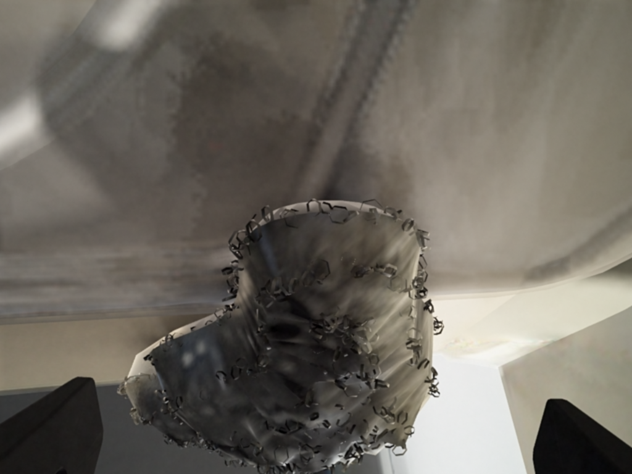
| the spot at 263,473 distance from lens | 14.1cm. |
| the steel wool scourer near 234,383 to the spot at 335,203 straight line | 5.3cm. |
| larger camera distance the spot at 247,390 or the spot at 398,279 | The spot at 247,390. |
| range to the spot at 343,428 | 13.5cm. |
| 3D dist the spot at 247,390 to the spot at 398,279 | 4.8cm. |
